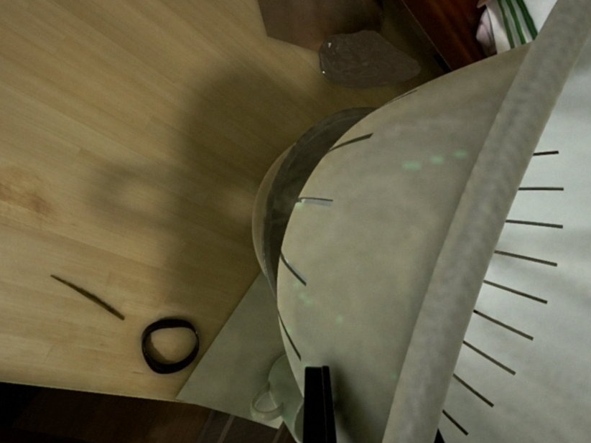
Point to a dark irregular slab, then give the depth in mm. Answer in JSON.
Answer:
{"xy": [339, 62], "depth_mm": 404}

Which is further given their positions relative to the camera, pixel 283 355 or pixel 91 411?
pixel 91 411

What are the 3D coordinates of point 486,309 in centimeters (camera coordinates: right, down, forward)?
(15.5, 7.1, 23.0)

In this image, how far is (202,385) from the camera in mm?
392

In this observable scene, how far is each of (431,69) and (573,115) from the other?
42.8 centimetres

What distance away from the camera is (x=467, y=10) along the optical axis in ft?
0.993

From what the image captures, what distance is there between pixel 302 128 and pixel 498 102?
1.185 feet

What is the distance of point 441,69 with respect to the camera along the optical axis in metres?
0.521

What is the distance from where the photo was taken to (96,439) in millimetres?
1207

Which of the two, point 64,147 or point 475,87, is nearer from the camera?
point 475,87

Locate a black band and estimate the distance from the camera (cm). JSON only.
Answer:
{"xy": [176, 367], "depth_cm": 36.7}

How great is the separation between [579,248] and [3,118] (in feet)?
1.543

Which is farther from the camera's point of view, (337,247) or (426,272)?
(337,247)

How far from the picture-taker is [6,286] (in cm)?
29.1

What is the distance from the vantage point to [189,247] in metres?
0.362

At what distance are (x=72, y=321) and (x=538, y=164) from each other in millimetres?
437

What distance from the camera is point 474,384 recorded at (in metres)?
0.205

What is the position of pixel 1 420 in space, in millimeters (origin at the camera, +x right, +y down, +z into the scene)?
(-738, 501, 790)

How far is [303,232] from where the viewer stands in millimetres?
114
